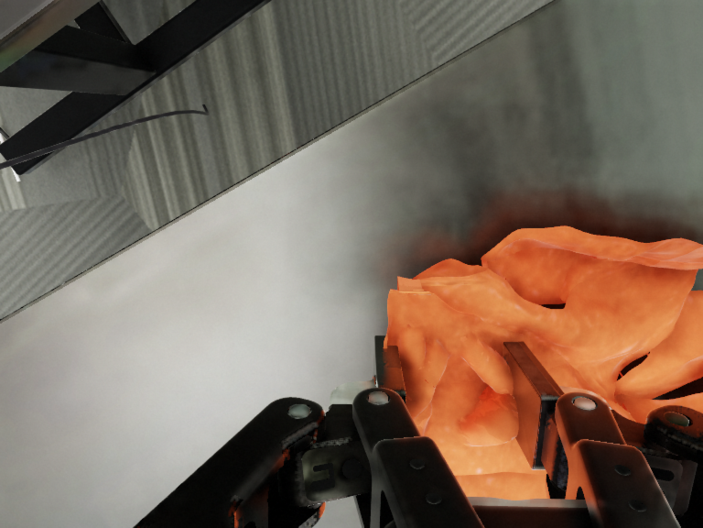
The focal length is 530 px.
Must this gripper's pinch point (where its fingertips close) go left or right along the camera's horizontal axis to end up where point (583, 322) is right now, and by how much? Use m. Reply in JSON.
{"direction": "right", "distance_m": 0.042}

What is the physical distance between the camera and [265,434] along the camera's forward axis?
0.359ft

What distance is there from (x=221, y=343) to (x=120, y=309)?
3.7 centimetres

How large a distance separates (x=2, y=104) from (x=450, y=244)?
1103mm

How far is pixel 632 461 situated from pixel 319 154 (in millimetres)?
119

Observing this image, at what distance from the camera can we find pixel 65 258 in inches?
41.94

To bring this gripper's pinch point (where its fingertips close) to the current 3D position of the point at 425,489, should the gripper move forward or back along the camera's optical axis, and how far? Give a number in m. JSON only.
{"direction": "back", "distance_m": 0.083}

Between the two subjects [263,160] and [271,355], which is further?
[263,160]

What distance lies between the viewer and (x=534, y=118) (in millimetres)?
165

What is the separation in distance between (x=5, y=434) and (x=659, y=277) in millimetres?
241

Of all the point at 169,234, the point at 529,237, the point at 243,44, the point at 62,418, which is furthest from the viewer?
the point at 243,44

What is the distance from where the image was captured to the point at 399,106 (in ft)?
0.540

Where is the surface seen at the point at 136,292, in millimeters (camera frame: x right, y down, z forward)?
(-75, 10, 184)

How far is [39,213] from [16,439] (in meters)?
0.986

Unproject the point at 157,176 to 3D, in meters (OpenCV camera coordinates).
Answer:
(-0.372, -0.168, 1.013)

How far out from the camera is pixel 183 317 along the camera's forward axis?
0.610ft

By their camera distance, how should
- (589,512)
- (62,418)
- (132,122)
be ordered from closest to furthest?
(589,512)
(62,418)
(132,122)

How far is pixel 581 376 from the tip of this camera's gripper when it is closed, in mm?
48

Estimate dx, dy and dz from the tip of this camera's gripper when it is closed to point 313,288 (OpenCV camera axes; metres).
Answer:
(-0.044, -0.024, 0.011)

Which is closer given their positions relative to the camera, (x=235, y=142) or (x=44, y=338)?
(x=44, y=338)

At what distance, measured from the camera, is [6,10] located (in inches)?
7.76

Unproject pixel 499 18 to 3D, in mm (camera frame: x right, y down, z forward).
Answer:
(257, -426, 917)

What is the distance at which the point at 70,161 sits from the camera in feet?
3.319

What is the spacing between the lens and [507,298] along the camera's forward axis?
16.0cm

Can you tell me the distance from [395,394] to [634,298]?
9.7 cm

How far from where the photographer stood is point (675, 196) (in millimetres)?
170
